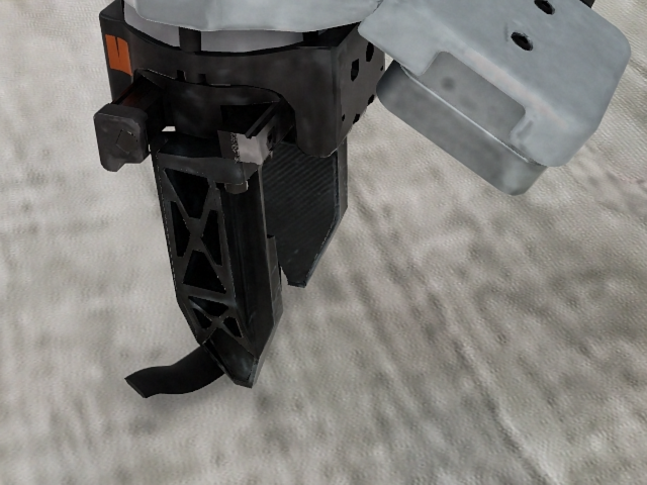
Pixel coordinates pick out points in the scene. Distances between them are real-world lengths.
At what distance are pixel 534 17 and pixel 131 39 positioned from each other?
0.093 m

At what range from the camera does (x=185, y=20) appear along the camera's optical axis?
0.277 m

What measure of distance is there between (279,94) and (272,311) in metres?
0.059

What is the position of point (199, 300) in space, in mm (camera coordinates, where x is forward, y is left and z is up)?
(324, 31, -15)

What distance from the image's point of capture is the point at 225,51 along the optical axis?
288mm

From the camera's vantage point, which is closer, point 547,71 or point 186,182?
point 547,71

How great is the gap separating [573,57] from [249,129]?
74mm

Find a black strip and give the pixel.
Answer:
(190, 375)

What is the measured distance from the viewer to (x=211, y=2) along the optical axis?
0.897 feet

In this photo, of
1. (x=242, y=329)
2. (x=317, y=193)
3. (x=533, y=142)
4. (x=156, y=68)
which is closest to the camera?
(x=533, y=142)

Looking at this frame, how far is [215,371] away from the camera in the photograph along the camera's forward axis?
1.154ft

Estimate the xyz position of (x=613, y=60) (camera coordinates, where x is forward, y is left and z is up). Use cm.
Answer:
(28.9, -6.5, 4.1)

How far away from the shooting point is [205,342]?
339 mm

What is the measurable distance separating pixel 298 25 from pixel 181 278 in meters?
0.075

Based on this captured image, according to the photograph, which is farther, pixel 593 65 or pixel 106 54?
pixel 106 54

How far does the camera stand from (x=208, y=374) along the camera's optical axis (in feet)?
1.149

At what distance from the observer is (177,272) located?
317 millimetres

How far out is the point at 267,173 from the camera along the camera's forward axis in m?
0.364
